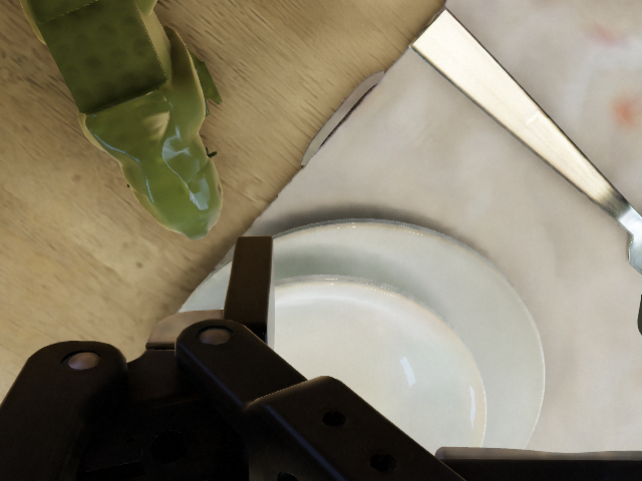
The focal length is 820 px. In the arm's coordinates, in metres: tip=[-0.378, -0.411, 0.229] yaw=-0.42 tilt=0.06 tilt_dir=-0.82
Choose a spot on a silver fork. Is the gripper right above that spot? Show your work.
Silver fork: at (497, 88)
Going straight down, the gripper lands at: (351, 67)
Offset right in the image ≈ 0.055 m
Offset up in the image ≈ -0.008 m
Image right, in the arm's axes = (cos(yaw), sin(yaw)) = (cos(-0.42), sin(-0.42)) = (0.913, -0.408)
Image up, in the arm's axes = (-sin(yaw), cos(yaw)) = (0.408, 0.913)
Move = offset right × image right + offset up × image up = 0.055 × (0.913, -0.408) + (-0.008) × (0.408, 0.913) = (0.047, -0.030) m
New position = tip + move = (-0.378, -0.411) + (0.047, -0.030) = (-0.331, -0.441) m
Distance to move = √(0.047² + (-0.030)²) = 0.056 m
Lined up (within 0.02 m)? 0.056 ≥ 0.02, so no
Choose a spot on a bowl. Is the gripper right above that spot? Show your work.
Bowl: at (299, 278)
Going straight down, the gripper lands at: (351, 67)
Offset right in the image ≈ -0.024 m
Offset up in the image ≈ -0.069 m
Image right, in the arm's axes = (cos(yaw), sin(yaw)) = (cos(-0.42), sin(-0.42)) = (0.913, -0.408)
Image up, in the arm's axes = (-sin(yaw), cos(yaw)) = (0.408, 0.913)
Move = offset right × image right + offset up × image up = -0.024 × (0.913, -0.408) + (-0.069) × (0.408, 0.913) = (-0.050, -0.053) m
New position = tip + move = (-0.378, -0.411) + (-0.050, -0.053) = (-0.428, -0.464) m
Distance to move = √((-0.050)² + (-0.053)²) = 0.073 m
Lined up (within 0.02 m)? 0.073 ≥ 0.02, so no
